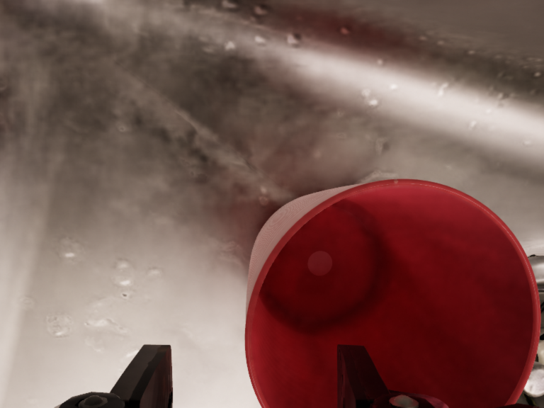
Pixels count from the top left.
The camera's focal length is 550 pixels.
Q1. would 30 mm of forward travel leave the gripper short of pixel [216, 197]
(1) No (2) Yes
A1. 2

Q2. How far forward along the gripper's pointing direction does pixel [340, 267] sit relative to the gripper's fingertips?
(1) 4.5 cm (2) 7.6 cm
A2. 2

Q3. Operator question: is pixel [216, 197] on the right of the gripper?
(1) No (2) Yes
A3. 1

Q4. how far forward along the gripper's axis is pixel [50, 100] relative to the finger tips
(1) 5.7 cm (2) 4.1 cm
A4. 1

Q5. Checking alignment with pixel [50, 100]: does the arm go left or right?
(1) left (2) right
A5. 1

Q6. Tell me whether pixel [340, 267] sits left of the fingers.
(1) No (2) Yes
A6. 1

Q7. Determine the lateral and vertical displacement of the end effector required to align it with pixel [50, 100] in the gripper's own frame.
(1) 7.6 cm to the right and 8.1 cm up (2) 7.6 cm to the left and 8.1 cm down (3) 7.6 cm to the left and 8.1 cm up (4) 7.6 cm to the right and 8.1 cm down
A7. 3

